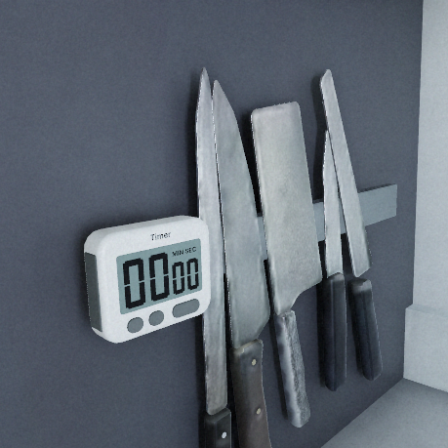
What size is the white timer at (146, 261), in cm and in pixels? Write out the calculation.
Real span ≈ 6.5 cm
Opposite edges: (140, 222), (158, 328)
Span in pixels = sqrt((158 - 140)^2 + (328 - 222)^2) = 108 px
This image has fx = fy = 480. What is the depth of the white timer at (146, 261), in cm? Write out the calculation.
Depth = focal length * real span / span in pixels = 480 * 6.5 / 108 = 28.9 cm
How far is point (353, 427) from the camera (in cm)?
54.8
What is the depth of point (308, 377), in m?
0.484
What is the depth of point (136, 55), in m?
0.302
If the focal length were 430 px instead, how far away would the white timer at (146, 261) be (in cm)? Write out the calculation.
Depth = focal length * real span / span in pixels = 430 * 6.5 / 108 = 25.9 cm
